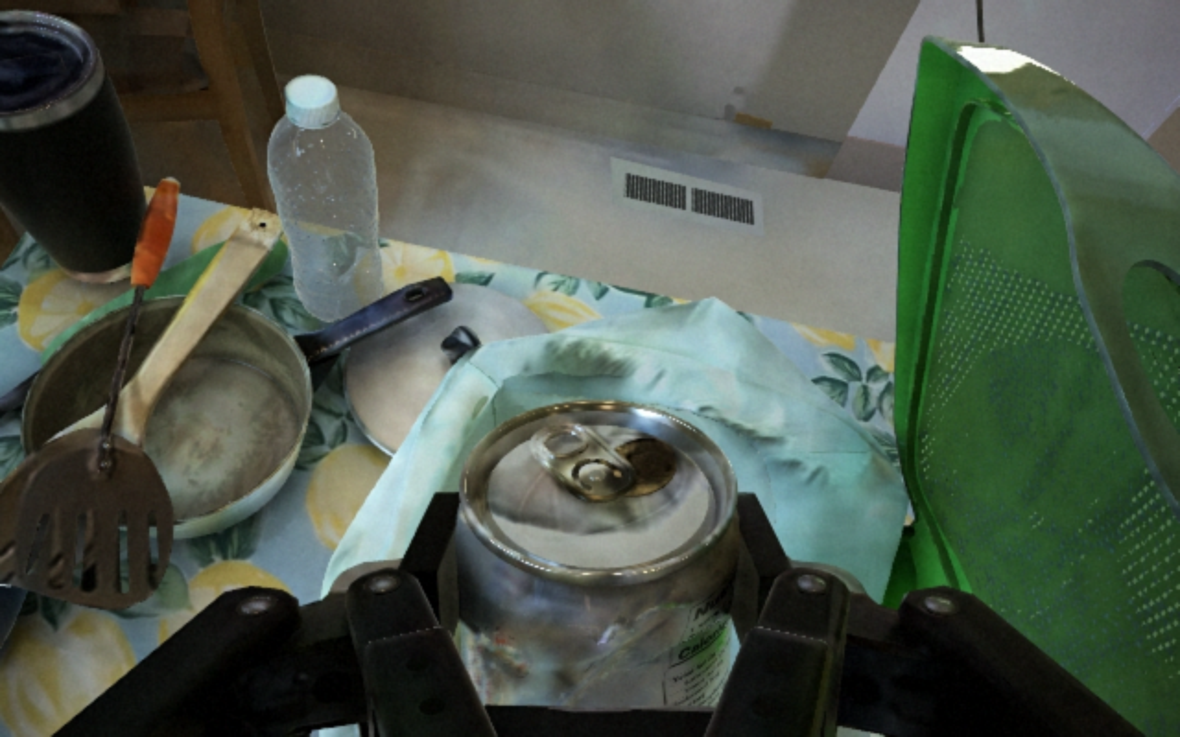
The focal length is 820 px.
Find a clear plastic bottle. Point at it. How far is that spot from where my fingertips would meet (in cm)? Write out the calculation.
Where the fingertips would meet: pixel (596, 524), depth: about 18.3 cm
Clear plastic bottle: pixel (334, 163), depth: about 47.4 cm
Ahead = object depth - fingertip depth = 47.4 - 18.3 = 29.1 cm
Right of the fingertips: about -15.0 cm
Down from the fingertips: about -15.4 cm
Straight-line distance = sqrt(ahead^2 + right^2 + down^2) = sqrt(29.1^2 + (-15.0)^2 + (-15.4)^2) = 36.2 cm
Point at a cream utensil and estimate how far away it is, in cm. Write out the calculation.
Pixel: (227, 273)
Edges: (121, 436), (267, 211)
Apparent span = sqrt((267 - 121)^2 + (436 - 211)^2) = 268 px
Physical span: about 18.0 cm
Depth = focal length * physical span / apparent span = 820 * 18.0 / 268 = 55.1 cm
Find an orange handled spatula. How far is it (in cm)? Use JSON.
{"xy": [54, 481], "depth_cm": 44.6}
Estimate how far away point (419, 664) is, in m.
0.105
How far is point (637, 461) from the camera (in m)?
0.167
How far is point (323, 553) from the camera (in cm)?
51.2
